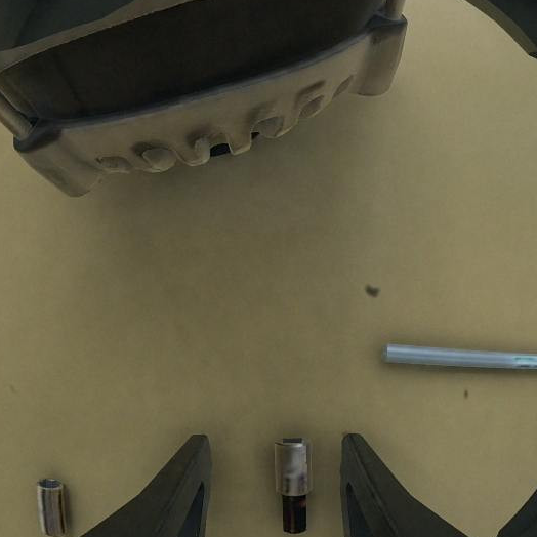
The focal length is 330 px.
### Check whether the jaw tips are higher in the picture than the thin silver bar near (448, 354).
Nope.

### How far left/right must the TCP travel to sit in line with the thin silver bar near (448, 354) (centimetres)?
Right 6.2 centimetres.

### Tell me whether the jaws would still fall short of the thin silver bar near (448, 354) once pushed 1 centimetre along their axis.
Yep.

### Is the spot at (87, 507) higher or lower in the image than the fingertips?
Lower.

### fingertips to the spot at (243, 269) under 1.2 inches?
Nope.

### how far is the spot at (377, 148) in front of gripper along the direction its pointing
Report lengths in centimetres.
7.9 centimetres.

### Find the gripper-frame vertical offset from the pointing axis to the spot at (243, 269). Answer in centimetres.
Up 4.2 centimetres.

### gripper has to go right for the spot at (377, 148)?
Yep.

